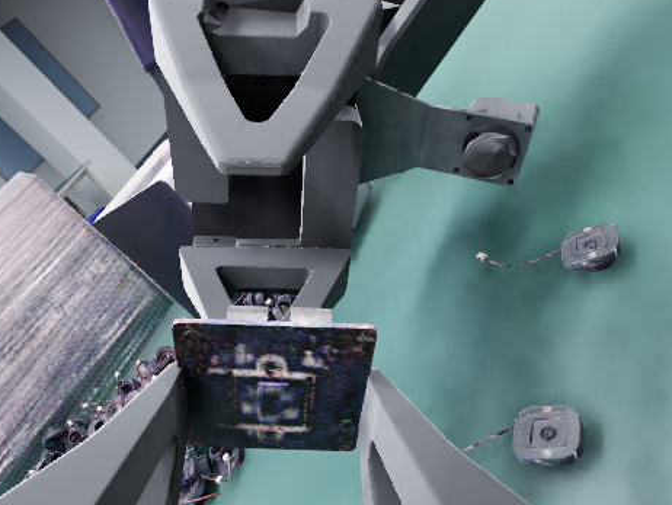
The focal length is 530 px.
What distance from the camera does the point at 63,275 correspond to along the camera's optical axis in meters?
0.534

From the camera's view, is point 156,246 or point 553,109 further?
point 156,246

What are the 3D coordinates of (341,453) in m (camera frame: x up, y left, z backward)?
(-0.114, -0.002, -0.288)

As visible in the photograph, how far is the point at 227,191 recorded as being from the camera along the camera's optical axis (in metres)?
0.196

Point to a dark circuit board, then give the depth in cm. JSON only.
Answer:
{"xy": [243, 396], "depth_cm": 10.5}

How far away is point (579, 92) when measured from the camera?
417 mm

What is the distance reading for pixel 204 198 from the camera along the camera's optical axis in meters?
0.197

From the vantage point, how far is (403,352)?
1.049 feet

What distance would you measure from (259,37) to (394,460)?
0.401 ft

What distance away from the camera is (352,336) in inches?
3.83

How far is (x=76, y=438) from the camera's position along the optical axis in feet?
1.563

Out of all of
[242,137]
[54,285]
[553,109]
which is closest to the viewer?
[242,137]

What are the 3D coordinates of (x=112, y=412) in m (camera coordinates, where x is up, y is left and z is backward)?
(-0.152, 0.212, -0.466)

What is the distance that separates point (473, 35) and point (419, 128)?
48.3cm

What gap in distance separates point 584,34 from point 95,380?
56.0 centimetres

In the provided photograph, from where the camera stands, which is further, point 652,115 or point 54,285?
point 54,285

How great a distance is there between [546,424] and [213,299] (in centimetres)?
14.5

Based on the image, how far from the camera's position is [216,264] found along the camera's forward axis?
0.646 ft
